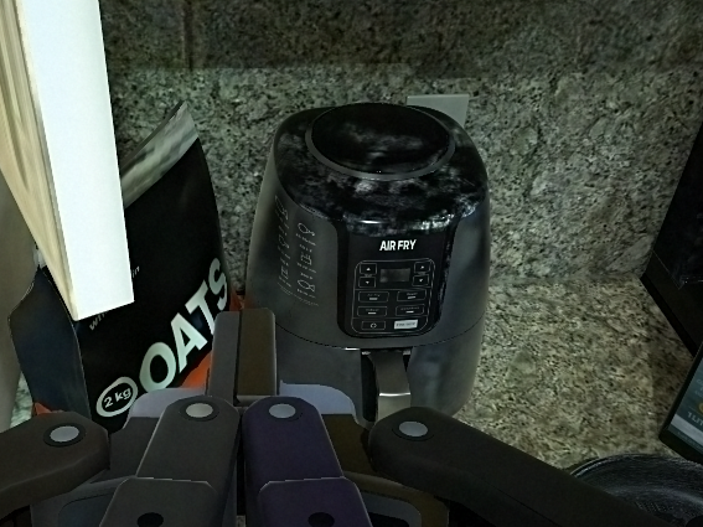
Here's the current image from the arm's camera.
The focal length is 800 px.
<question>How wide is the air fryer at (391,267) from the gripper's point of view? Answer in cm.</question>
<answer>24.0</answer>
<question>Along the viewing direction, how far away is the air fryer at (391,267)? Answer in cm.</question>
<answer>74.2</answer>
